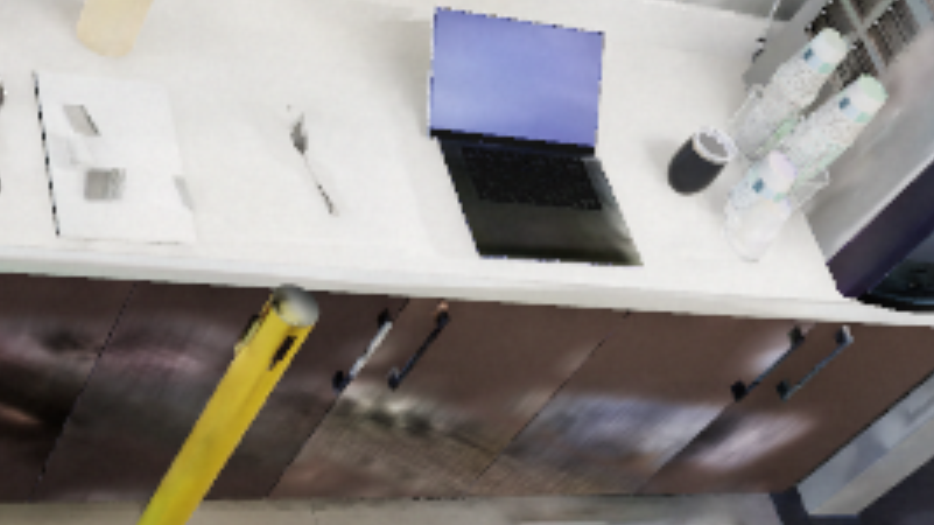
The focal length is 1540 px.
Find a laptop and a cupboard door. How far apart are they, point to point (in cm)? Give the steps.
Laptop: pixel (498, 145), depth ≈ 260.8 cm
Cupboard door: pixel (376, 446), depth ≈ 285.6 cm
Offset across the image ≈ 57.4 cm
Depth offset = 285.6 − 260.8 = 24.8 cm
Total distance = √(offset across the image² + depth offset²) = √(57.4² + 24.8²) = 62.5 cm
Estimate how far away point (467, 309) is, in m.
2.52
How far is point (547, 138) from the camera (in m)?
2.65
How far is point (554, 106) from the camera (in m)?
2.65
